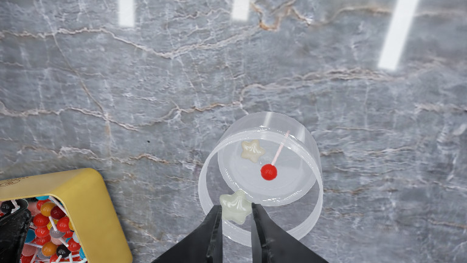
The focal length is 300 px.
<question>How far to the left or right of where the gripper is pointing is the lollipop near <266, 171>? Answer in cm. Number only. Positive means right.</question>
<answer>2.3</answer>
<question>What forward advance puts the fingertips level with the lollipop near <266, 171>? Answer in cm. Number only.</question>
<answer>6.8</answer>
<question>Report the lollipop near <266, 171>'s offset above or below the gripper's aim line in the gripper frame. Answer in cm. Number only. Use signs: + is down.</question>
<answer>-1.8</answer>
